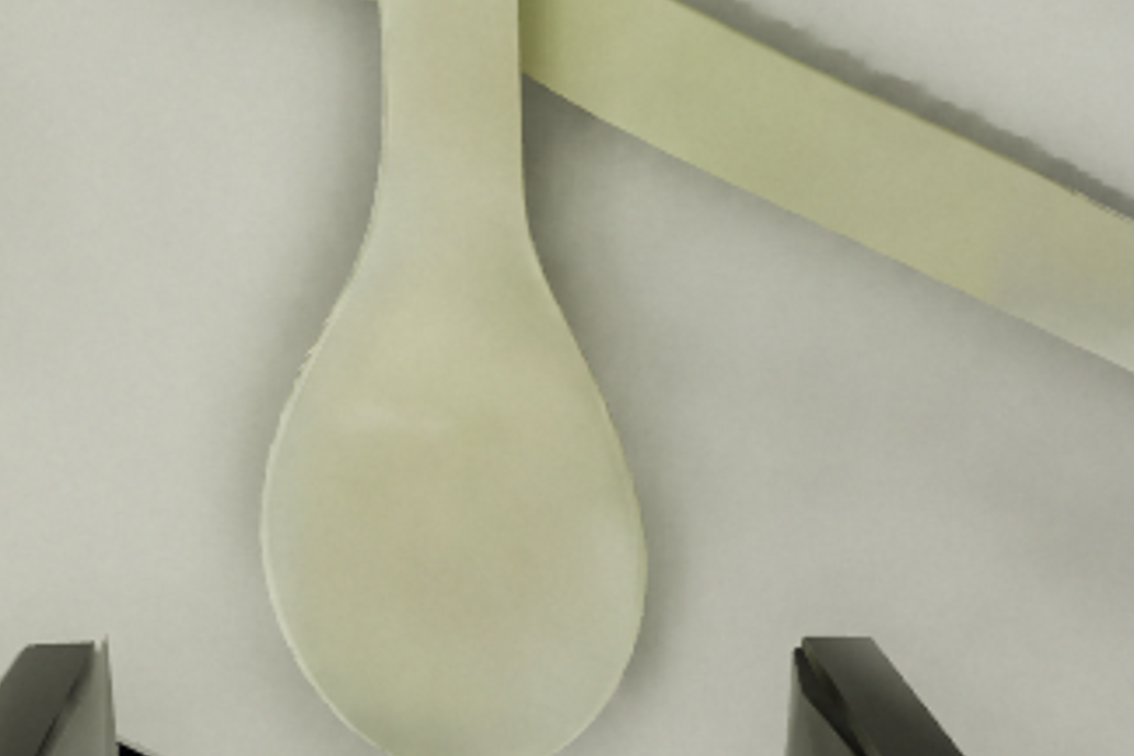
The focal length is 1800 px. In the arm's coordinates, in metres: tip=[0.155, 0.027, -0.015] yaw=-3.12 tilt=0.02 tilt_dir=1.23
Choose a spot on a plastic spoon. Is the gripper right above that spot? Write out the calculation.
Plastic spoon: pixel (463, 428)
Going straight down, the gripper lands at: (451, 595)
Error right in the picture: about 0.001 m
Error up in the picture: about 0.017 m
Picture right, in the arm's axes = (cos(yaw), sin(yaw)) = (cos(-3.12), sin(-3.12)) = (-1.000, -0.022)
Picture up, in the arm's axes = (-sin(yaw), cos(yaw)) = (0.022, -1.000)
Move = error right * picture right + error up * picture up = 0.001 * (-1.000, -0.022) + 0.017 * (0.022, -1.000) = (-0.001, -0.017) m
New position = tip + move = (0.155, 0.027) + (-0.001, -0.017) = (0.154, 0.010) m
Distance to move = sqrt((-0.001)^2 + (-0.017)^2) = 0.017 m
Lined up (within 0.02 m)? 0.017 < 0.02, so yes
